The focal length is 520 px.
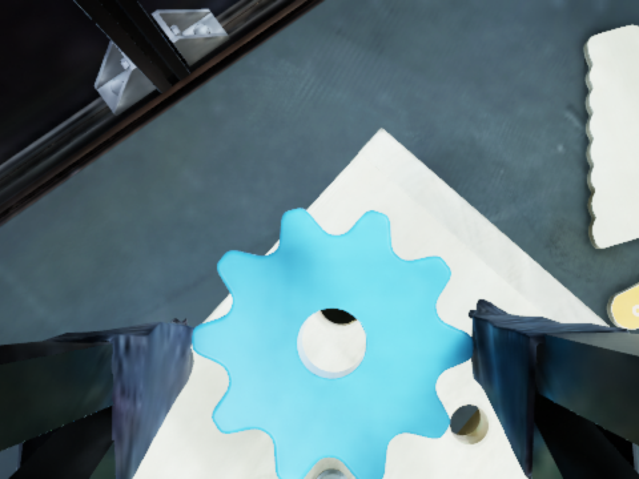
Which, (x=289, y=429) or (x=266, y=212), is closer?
(x=289, y=429)

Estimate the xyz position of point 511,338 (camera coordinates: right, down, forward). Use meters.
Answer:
(0.030, 0.016, 0.080)

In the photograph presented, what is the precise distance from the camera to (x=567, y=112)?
0.306 m

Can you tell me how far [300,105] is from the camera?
12.51 inches

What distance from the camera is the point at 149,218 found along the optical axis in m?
0.316

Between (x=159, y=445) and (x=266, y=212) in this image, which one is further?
(x=266, y=212)

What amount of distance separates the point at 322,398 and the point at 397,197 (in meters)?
0.095

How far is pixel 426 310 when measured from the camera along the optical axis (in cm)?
9.9

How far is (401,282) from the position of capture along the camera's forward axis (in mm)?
100

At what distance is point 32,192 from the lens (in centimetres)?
31.8

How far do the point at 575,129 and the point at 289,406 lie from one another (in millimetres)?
278

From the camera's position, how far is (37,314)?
315 mm

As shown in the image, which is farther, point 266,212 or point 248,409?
point 266,212

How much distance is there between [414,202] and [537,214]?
156mm

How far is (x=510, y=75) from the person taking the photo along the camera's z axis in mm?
311

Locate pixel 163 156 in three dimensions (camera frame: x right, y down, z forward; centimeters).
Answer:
(-9.2, -5.0, 32.0)

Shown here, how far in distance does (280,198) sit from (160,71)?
95mm
